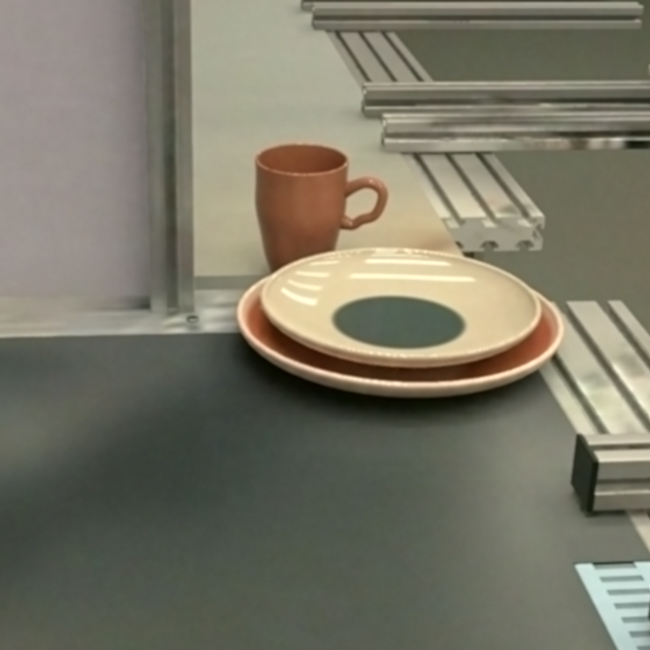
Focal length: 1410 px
How far is the spot at x=375, y=14 from where the picture was taken in centimetres?
That's 181.4 cm.

For this photo, is the terracotta mug at pixel x=309, y=215 or the spot at x=18, y=551 closer to the camera?
The spot at x=18, y=551 is the nearer one.

Please determine how far apart the spot at x=18, y=551 and the cream plate at pixel x=422, y=327 are. [centimetres]
Looks like 32.5 cm.

Please estimate how far the spot at x=234, y=344 lies from the terracotta mug at pixel x=309, y=215. [centimetres]
It's about 12.1 cm.

Would you say the cream plate at pixel x=422, y=327 lies more than 70 cm from where the camera is? Reply YES or NO.
YES

Tell me: the spot at x=81, y=3 or the spot at x=482, y=21, which is nearer the camera?
The spot at x=81, y=3, I think.

I want to know how far the spot at x=518, y=632 is from the camera. [centimetres]
Roughly 63.6 cm.

Quick one: depth of the spot at x=234, y=344 in centimetres?
About 91.3 cm from the camera.

